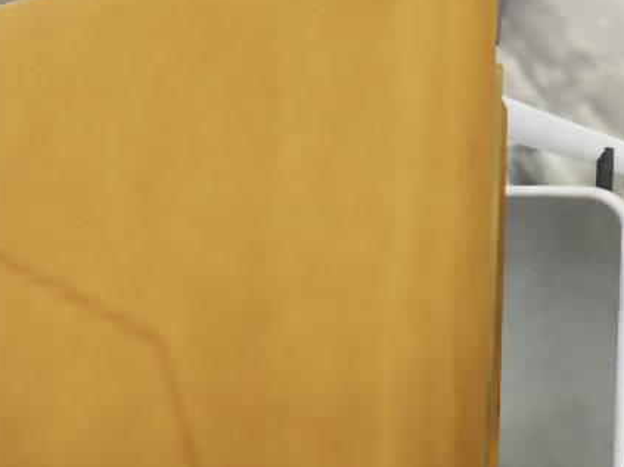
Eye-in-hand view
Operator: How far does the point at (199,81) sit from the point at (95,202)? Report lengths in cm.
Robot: 2.4 cm
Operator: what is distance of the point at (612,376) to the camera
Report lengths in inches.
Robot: 12.6 in
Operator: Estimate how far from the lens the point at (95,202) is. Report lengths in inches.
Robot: 2.6 in
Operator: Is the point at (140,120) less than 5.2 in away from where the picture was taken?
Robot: Yes
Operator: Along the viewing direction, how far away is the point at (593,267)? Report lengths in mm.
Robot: 329 mm
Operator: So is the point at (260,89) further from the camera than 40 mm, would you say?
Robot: Yes
